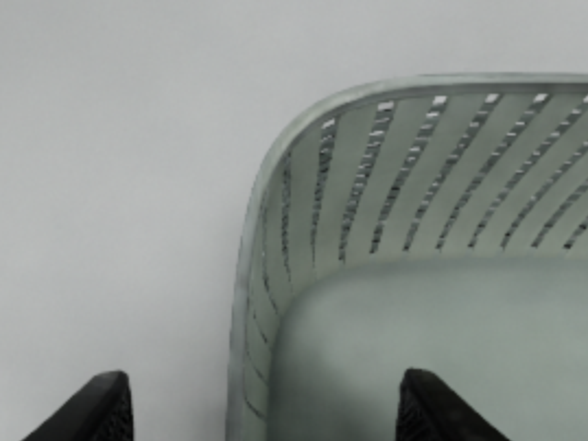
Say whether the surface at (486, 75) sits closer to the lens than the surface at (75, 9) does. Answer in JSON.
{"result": true}
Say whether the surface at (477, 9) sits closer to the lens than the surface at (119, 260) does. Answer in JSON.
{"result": false}
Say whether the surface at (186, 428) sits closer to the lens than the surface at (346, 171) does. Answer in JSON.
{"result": false}
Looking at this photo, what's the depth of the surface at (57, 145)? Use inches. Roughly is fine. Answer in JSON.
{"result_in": 9}
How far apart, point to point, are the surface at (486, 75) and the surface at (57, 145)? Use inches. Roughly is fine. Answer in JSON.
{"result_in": 6}
